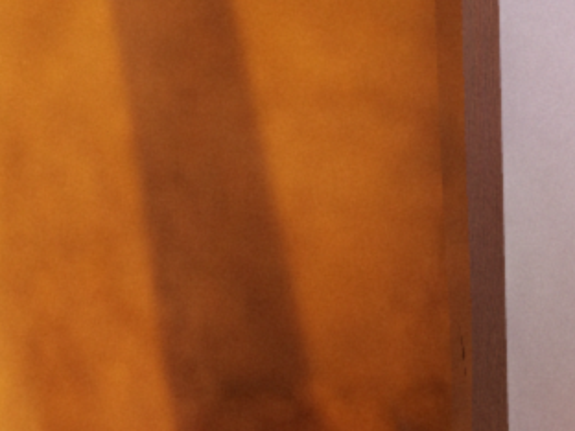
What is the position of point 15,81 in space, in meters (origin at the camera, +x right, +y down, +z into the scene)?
(-0.016, -0.008, 0.088)

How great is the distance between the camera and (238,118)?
81 millimetres

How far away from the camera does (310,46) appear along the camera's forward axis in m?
0.08

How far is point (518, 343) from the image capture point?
74.8cm

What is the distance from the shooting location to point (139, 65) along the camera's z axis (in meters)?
0.08

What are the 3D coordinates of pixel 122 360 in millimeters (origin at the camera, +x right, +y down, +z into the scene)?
(-9, 8, 79)

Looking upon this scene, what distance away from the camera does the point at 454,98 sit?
0.08m

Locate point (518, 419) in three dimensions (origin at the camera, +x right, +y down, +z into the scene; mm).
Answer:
(123, 108, 769)

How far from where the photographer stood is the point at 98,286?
0.265ft

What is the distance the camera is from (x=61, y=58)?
0.283ft

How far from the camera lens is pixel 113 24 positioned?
0.280 ft

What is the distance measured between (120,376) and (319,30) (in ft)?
0.07

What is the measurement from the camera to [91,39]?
0.281 ft
